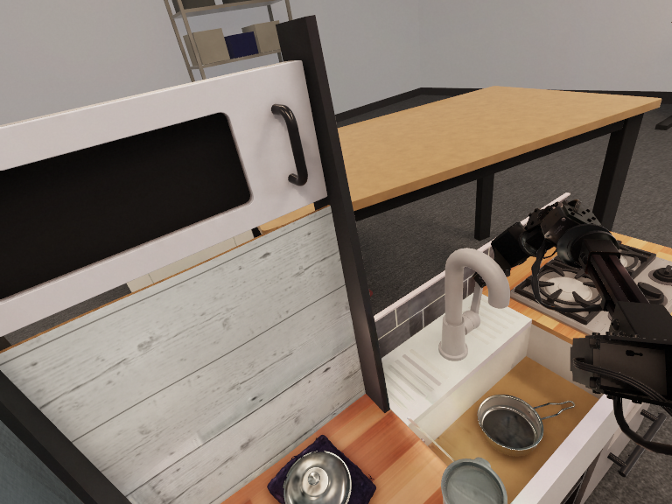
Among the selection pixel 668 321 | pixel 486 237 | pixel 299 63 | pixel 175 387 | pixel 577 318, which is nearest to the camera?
pixel 668 321

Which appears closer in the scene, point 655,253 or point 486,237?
point 655,253

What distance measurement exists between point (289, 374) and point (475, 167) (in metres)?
0.661

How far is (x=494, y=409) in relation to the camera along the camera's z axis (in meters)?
0.628

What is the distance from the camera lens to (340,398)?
55.0cm

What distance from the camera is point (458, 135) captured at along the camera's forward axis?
1.033 meters

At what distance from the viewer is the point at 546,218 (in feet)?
1.308

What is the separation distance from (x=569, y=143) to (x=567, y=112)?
12.6 cm

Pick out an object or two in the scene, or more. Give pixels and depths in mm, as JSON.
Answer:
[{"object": "silver pot", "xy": [521, 433], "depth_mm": 587}, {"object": "folded purple cloth", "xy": [363, 485], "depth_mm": 460}, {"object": "tap spout", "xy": [451, 314], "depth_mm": 570}, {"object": "tap lever", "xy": [476, 301], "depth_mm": 608}, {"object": "microwave door", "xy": [106, 206], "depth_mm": 284}]

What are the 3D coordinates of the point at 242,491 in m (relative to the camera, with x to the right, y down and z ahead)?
(-0.127, 0.325, 0.487)

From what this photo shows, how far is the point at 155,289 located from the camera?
325 mm

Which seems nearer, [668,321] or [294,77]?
[668,321]

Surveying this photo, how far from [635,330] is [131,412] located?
433 millimetres

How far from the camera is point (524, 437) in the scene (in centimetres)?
58.0

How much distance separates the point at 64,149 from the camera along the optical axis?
25.4cm

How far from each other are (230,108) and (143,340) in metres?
0.227

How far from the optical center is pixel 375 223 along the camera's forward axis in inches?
85.70

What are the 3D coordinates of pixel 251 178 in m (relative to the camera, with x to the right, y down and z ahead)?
(-0.080, -0.070, 0.341)
